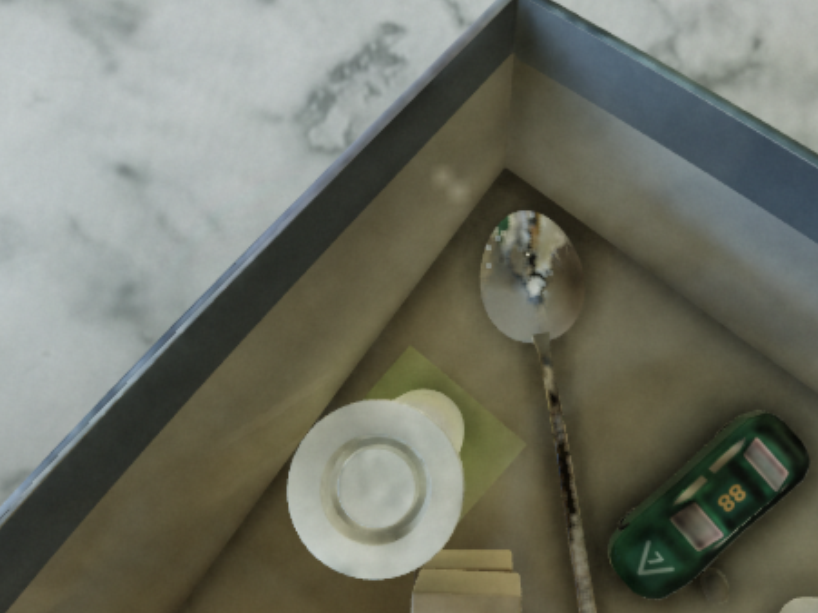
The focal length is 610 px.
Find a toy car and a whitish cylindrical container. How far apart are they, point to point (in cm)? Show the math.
Toy car: at (679, 523), depth ≈ 19.1 cm
Whitish cylindrical container: at (347, 479), depth ≈ 12.0 cm
Offset across the image ≈ 9.2 cm
Depth offset = 19.1 − 12.0 = 7.1 cm
Distance = √(offset across the image² + depth offset²) = √(9.2² + 7.1²) = 11.6 cm
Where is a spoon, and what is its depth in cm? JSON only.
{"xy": [552, 283], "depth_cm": 20.5}
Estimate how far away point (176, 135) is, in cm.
21.3
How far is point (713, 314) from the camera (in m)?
0.205
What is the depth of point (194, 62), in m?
0.214
